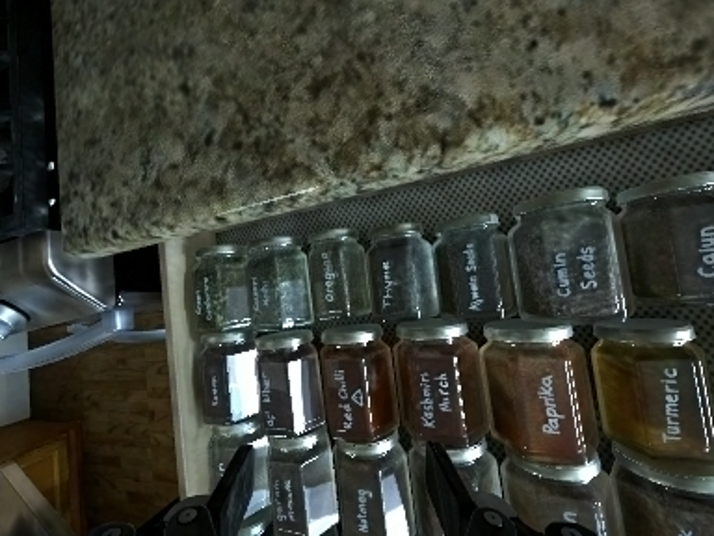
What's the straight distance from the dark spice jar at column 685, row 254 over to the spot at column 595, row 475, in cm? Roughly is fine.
17 cm
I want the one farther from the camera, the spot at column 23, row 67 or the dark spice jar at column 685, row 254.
the spot at column 23, row 67
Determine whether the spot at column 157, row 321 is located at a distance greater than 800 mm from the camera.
yes
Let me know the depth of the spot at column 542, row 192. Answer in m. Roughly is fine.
0.30 m
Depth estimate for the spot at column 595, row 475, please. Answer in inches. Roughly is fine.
9 in
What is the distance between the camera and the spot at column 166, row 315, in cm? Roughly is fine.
33 cm
